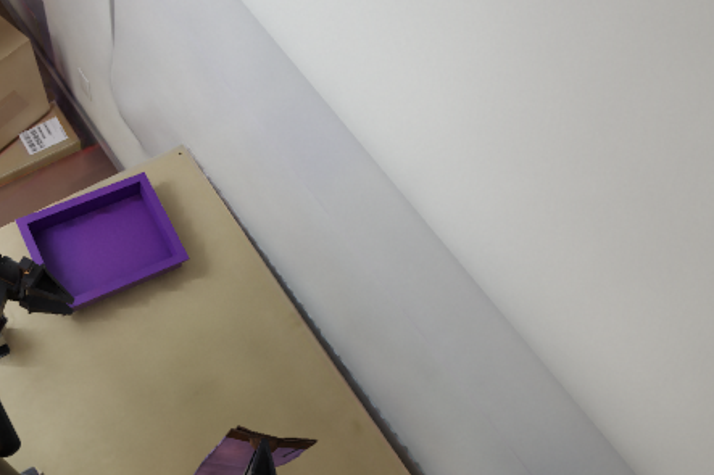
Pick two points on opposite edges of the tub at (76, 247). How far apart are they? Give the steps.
Actual span: about 27.1 cm
Opposite edges: (83, 195), (124, 291)
Span in the image = sqrt((124 - 83)^2 + (291 - 195)^2) = 104 px
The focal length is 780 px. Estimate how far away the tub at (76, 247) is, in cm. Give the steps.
Distance = focal length * actual span / span in the image = 780 * 27.1 / 104 = 203.2 cm
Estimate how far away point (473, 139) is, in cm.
110.6
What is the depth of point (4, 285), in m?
1.343
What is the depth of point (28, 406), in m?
1.789
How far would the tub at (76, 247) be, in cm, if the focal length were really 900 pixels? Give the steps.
Distance = focal length * actual span / span in the image = 900 * 27.1 / 104 = 234.5 cm
